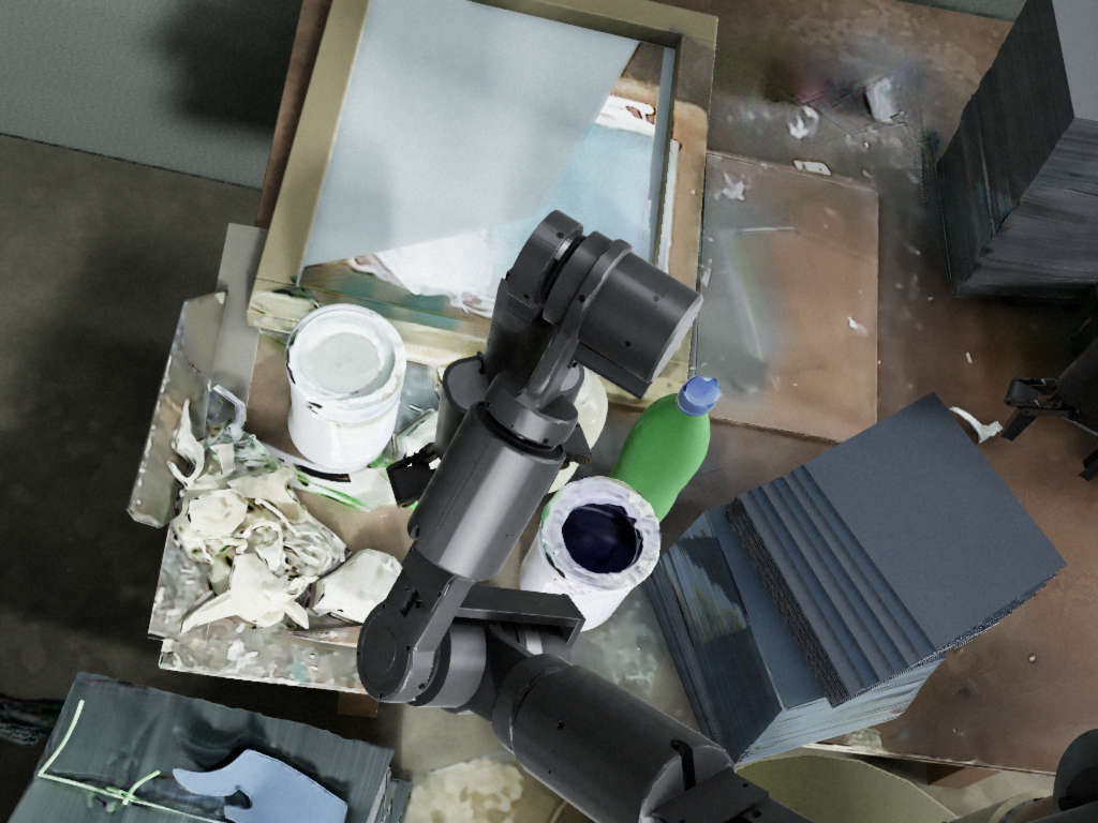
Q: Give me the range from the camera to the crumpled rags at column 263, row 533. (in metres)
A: 1.29 metres
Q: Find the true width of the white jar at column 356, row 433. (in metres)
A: 0.10 metres
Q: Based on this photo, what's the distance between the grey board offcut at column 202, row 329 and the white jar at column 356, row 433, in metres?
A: 0.23 metres
